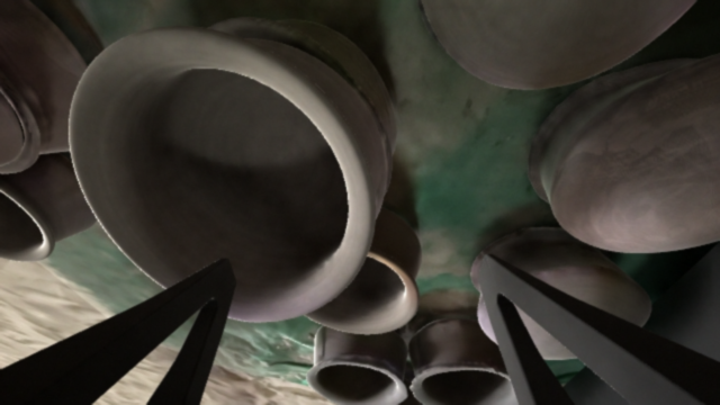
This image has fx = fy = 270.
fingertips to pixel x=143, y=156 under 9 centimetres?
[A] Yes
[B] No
[B] No
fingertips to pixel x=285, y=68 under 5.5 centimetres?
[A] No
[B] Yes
[A] No
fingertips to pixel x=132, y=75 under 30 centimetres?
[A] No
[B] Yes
[B] Yes
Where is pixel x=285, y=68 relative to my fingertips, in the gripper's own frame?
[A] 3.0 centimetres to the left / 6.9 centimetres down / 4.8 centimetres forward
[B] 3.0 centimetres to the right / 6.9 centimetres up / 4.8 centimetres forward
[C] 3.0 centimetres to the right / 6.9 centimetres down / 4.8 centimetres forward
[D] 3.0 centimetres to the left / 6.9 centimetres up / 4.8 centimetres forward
[D] 3.0 centimetres to the left / 6.9 centimetres up / 4.8 centimetres forward
